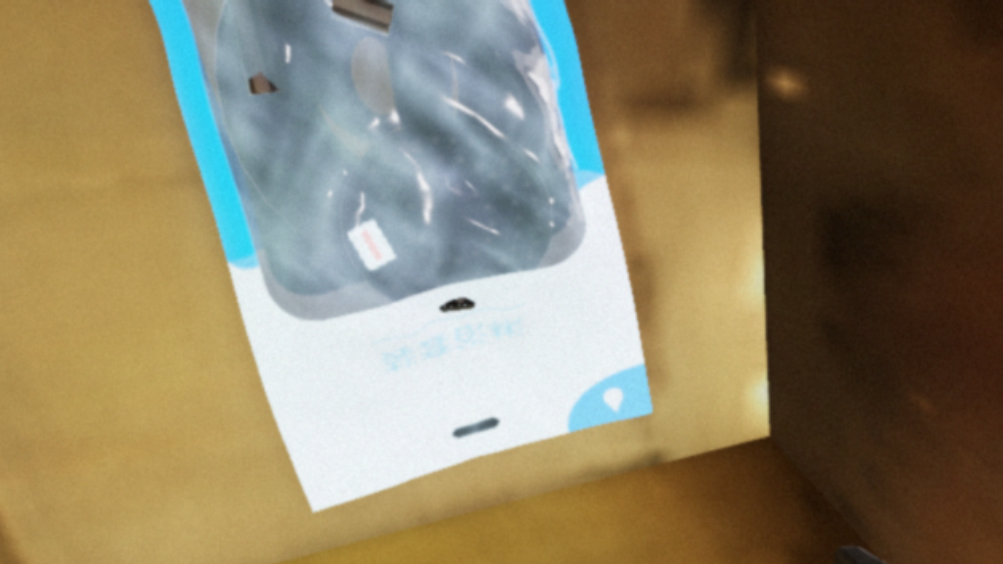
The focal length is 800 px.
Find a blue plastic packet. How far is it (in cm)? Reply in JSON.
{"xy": [371, 336], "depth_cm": 33.4}
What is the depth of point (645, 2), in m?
0.35
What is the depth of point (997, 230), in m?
0.26
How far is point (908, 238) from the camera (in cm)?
30.8
